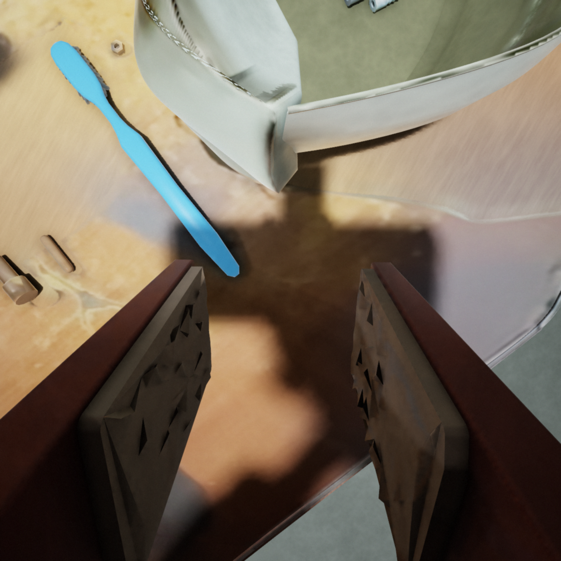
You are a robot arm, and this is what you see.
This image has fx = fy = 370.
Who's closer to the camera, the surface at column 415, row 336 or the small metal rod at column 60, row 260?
The surface at column 415, row 336.
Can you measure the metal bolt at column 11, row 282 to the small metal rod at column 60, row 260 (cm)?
3.0 cm.
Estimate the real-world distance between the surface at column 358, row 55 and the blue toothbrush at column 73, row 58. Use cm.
17.6 cm.
